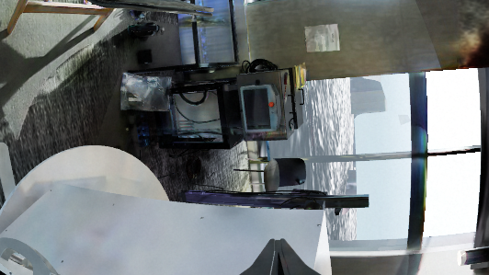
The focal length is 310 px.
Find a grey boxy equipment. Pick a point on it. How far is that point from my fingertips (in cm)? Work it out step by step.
Where the fingertips would meet: pixel (276, 246), depth ≈ 11.1 cm
Grey boxy equipment: pixel (253, 105), depth ≈ 195.2 cm
Ahead = object depth - fingertip depth = 195.2 - 11.1 = 184.1 cm
Right of the fingertips ≈ -13.2 cm
Down from the fingertips ≈ 1.3 cm
Total distance = √(ahead² + right² + down²) = √(184.1² + (-13.2)² + 1.3²) = 184.6 cm
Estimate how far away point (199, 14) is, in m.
1.34
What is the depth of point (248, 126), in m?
1.98
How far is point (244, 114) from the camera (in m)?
1.98
